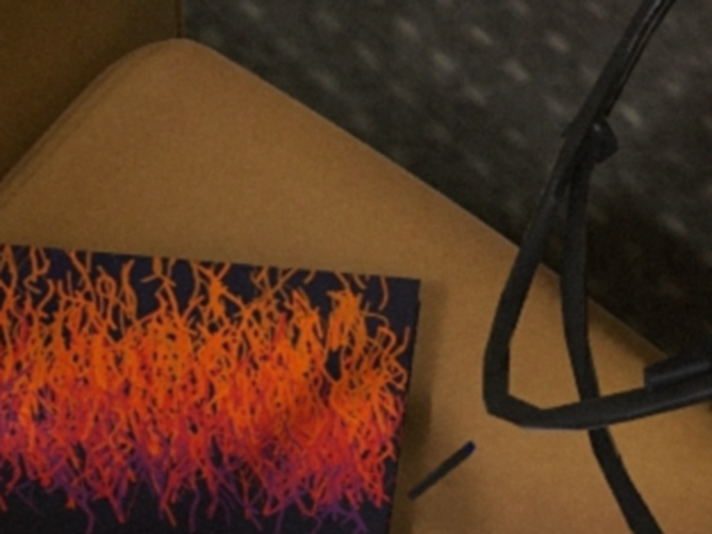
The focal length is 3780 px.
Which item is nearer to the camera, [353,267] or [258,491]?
[258,491]

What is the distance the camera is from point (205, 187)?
1306 millimetres

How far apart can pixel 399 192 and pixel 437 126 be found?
0.535 meters

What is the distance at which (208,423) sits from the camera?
3.963 ft

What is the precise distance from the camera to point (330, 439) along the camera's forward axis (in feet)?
3.948

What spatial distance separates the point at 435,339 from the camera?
4.173ft

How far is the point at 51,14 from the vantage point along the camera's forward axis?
1.297 meters

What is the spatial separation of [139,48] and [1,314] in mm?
155

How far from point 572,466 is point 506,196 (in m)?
0.595

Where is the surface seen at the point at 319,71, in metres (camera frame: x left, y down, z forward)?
(0.018, -0.097, 1.867)

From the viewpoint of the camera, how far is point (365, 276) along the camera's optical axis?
1.244 metres

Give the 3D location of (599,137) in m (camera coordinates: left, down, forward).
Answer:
(-0.057, -0.030, 0.883)

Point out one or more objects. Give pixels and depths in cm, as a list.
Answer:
- spiral notebook [144, 471]: 119.7 cm

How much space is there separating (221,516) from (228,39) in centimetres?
71.7

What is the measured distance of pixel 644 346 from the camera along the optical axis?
1307mm

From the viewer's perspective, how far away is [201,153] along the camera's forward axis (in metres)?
1.314
